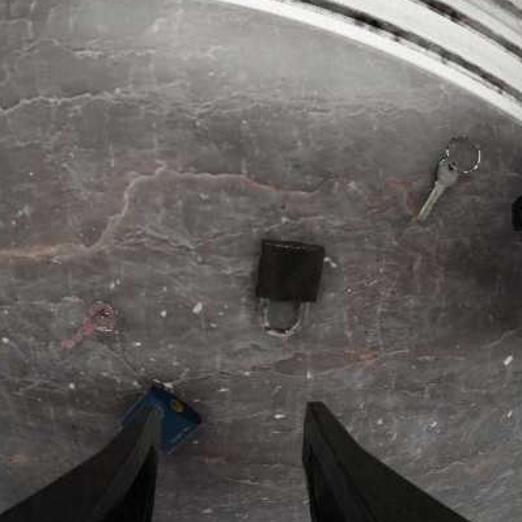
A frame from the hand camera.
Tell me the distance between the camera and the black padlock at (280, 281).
18.4 centimetres
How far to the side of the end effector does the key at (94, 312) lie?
7.8 centimetres left
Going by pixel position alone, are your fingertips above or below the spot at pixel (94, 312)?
Below
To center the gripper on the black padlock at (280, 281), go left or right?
Right
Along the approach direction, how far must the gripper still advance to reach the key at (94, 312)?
8.1 centimetres
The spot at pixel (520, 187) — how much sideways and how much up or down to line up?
17.8 centimetres right / 6.7 centimetres up
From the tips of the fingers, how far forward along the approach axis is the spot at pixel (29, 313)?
8.3 centimetres
